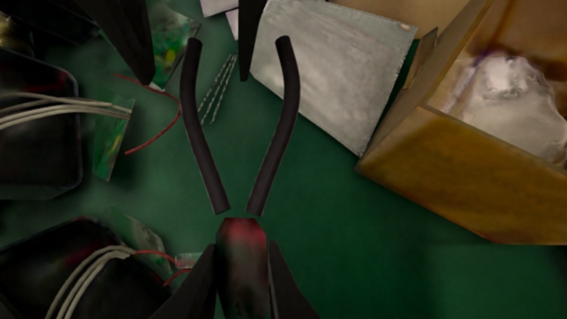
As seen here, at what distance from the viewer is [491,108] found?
0.27 metres

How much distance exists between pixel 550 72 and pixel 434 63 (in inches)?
5.32

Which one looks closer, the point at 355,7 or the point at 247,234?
the point at 247,234

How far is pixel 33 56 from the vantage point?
284mm

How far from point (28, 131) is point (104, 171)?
8.9 centimetres

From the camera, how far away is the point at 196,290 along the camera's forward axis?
91 mm

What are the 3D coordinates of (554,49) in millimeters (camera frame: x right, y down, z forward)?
(211, -85, 255)

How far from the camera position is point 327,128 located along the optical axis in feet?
1.00

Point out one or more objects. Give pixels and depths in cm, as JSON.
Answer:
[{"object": "black handled pliers", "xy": [249, 307], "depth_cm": 11.7}]

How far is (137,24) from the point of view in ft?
0.42

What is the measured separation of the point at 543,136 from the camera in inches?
9.52

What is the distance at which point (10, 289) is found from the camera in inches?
7.52

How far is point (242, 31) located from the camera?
11.6 centimetres

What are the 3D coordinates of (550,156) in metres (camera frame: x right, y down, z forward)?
(0.195, -0.002, 0.237)

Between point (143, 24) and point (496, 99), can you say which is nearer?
point (143, 24)

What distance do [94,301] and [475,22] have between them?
0.32 meters

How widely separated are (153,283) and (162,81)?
0.642 feet
